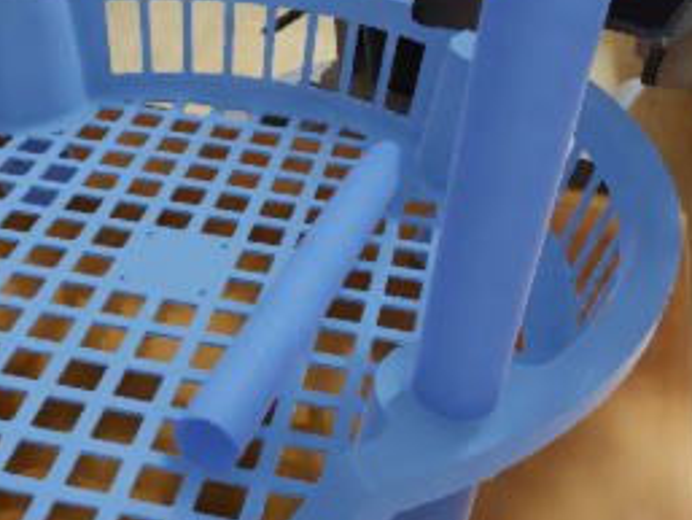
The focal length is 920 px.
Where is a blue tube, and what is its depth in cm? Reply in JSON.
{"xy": [537, 4], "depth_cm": 15.0}
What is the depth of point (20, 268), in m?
0.341
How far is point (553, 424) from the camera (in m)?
0.218
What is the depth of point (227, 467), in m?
0.268
